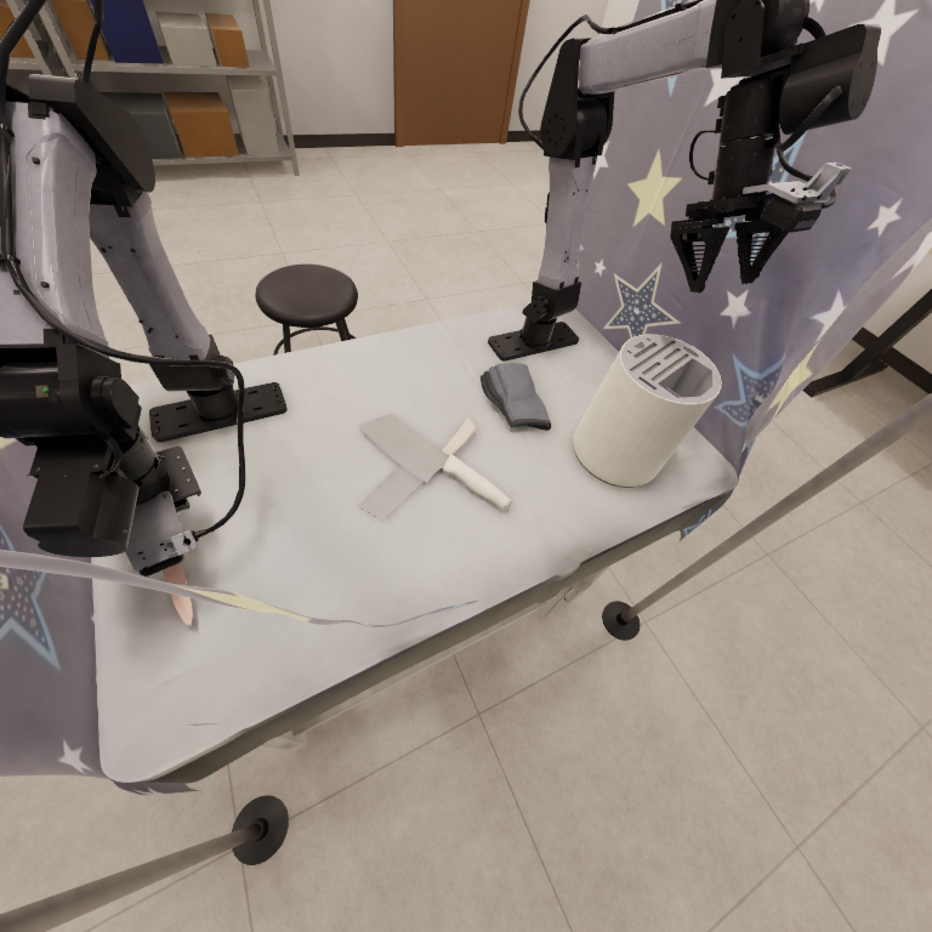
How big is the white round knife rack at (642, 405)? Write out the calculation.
Actual span ~ 24.5 cm
Opposite edges: (592, 474), (689, 344)
Span in the image = sqrt((689 - 592)**2 + (474 - 344)**2) = 162 px
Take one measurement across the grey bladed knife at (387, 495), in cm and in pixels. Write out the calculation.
Actual span ~ 9.2 cm
Opposite edges: (369, 513), (411, 473)
Span in the image = sqrt((411 - 369)**2 + (513 - 473)**2) = 58 px
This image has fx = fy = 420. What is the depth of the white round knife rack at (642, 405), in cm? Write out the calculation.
Distance = focal length * actual span / span in the image = 420 * 24.5 / 162 = 63.5 cm
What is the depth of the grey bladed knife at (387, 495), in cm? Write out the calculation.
Distance = focal length * actual span / span in the image = 420 * 9.2 / 58 = 66.6 cm
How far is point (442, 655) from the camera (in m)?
1.059
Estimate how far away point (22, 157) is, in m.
0.312
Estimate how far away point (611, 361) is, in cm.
91.9
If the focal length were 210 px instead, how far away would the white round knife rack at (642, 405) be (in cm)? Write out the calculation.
Distance = focal length * actual span / span in the image = 210 * 24.5 / 162 = 31.8 cm
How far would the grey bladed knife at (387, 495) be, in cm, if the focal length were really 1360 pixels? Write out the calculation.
Distance = focal length * actual span / span in the image = 1360 * 9.2 / 58 = 215.7 cm
